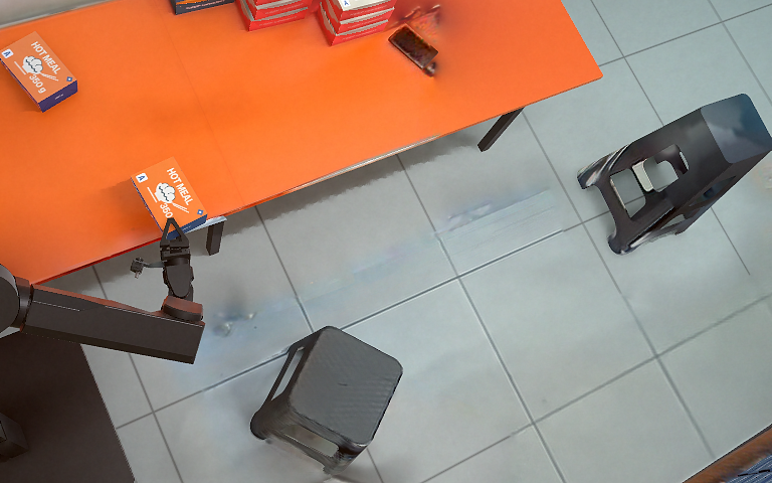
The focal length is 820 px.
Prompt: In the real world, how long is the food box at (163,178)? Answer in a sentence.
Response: The span of the food box at (163,178) along its longest direction is 0.18 metres.

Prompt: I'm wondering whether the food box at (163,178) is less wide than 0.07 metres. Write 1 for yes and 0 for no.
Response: 0

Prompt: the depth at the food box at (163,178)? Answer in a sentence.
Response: The camera sees the food box at (163,178) at a depth of 1.98 metres.

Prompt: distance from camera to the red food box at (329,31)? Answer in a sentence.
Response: The red food box at (329,31) is at a depth of 2.35 metres.

